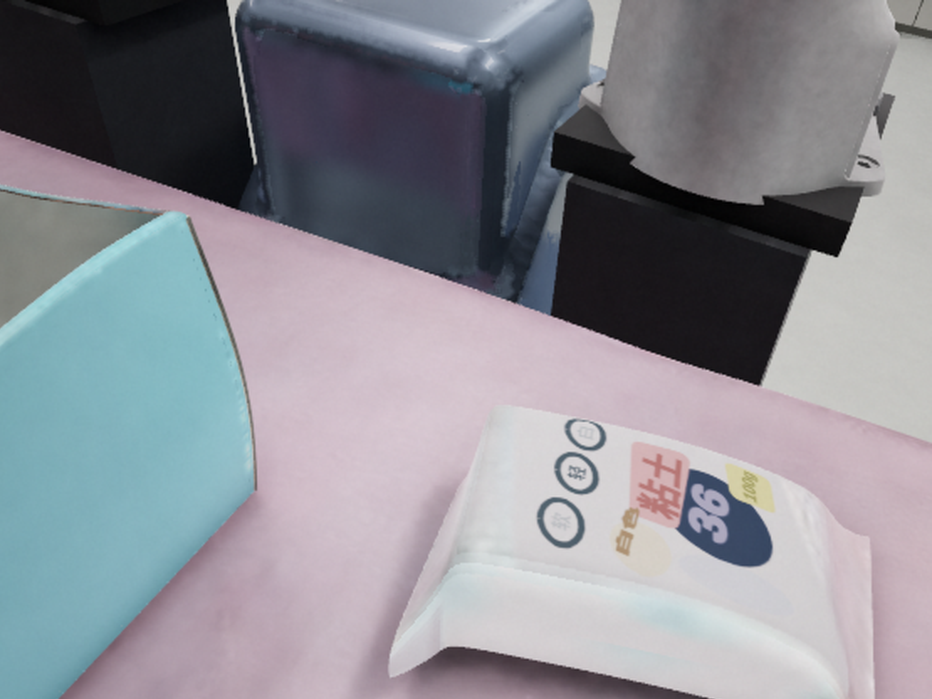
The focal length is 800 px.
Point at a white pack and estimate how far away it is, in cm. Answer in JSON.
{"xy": [607, 575], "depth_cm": 20.3}
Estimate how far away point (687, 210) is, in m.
0.44
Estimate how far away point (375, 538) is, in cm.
25.8
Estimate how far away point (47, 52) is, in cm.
55.6
